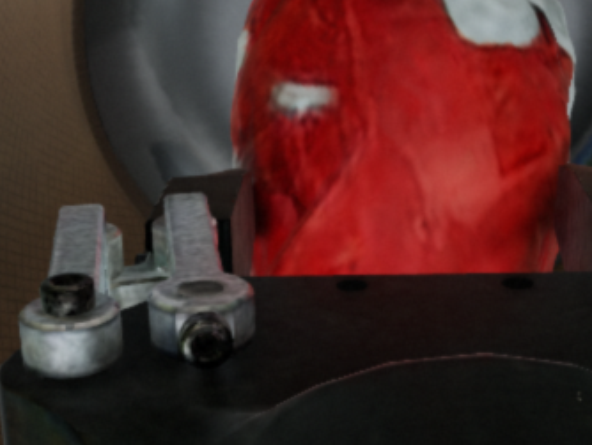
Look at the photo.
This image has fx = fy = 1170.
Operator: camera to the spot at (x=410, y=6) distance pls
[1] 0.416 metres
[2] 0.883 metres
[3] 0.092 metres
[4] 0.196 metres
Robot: [4] 0.196 metres
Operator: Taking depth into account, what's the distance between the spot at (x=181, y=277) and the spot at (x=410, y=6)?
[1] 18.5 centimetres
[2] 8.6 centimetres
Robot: [2] 8.6 centimetres
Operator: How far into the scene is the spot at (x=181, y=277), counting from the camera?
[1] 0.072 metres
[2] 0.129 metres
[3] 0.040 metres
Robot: [2] 0.129 metres
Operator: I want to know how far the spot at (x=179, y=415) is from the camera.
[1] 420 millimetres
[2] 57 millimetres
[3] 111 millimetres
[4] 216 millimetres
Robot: [3] 111 millimetres
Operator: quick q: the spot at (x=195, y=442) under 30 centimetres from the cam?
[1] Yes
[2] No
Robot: [1] Yes
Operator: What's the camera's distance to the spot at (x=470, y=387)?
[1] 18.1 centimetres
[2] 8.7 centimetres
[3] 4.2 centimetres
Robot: [2] 8.7 centimetres
